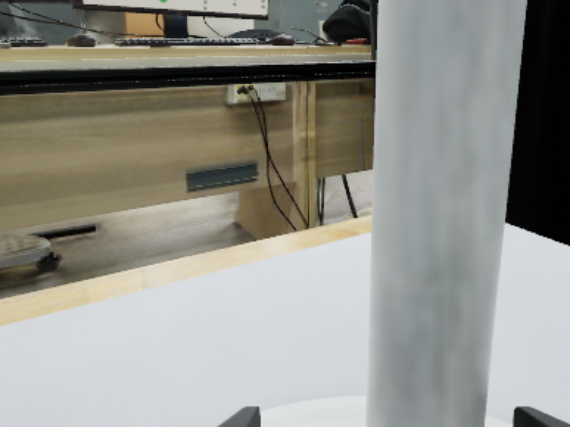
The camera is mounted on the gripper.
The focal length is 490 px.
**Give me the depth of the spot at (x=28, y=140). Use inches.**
It's roughly 47.9 in from the lens.

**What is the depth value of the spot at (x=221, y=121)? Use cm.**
141.4 cm.

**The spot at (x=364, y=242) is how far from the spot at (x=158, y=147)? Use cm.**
My estimate is 107.0 cm.

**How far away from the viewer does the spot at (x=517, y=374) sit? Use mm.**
234 mm, roughly.

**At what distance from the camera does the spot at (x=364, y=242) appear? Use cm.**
That's 38.6 cm.

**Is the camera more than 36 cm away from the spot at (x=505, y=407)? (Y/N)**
N

